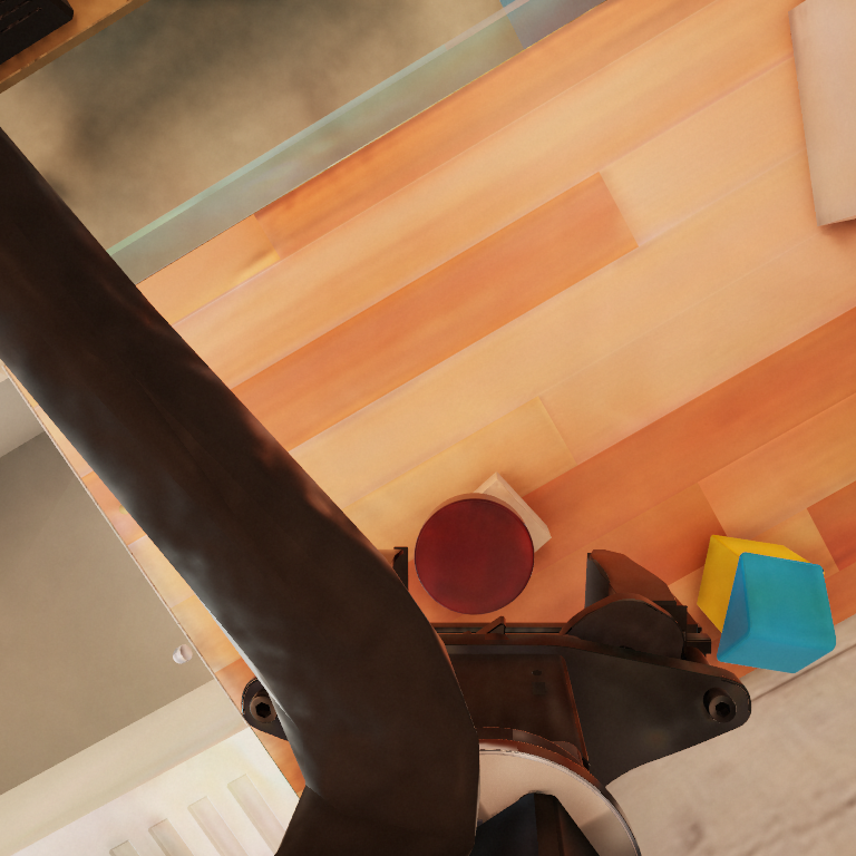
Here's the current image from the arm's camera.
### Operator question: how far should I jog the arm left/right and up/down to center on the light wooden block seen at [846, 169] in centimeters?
right 12.1cm, up 13.6cm

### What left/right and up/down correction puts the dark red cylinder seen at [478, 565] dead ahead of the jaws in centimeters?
left 0.6cm, up 0.2cm

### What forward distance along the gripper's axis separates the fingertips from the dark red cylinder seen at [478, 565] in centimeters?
1.3cm

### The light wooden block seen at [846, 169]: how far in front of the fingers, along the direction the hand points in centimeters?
3.3cm

